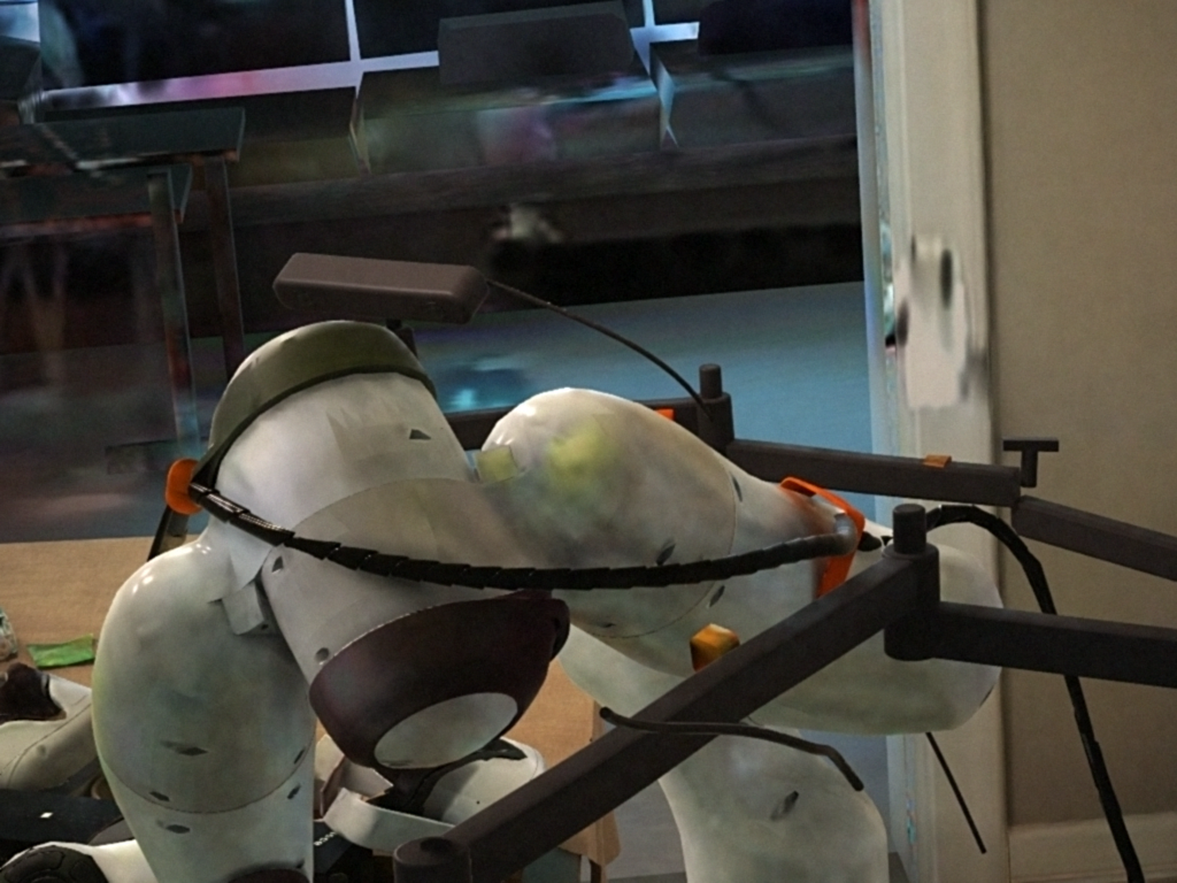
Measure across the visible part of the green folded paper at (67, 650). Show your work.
Physical span ~ 5.5 cm
Opposite edges: (32, 656), (91, 647)
Apparent span = sqrt((91 - 32)**2 + (656 - 647)**2) = 60 px
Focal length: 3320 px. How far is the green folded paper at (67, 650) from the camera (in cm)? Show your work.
Depth = focal length * physical span / apparent span = 3320 * 5.5 / 60 = 304.3 cm
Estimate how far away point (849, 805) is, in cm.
180.4
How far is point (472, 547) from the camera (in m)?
1.492
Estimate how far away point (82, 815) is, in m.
2.509
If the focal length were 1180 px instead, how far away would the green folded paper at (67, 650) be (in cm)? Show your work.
Depth = focal length * physical span / apparent span = 1180 * 5.5 / 60 = 108.2 cm
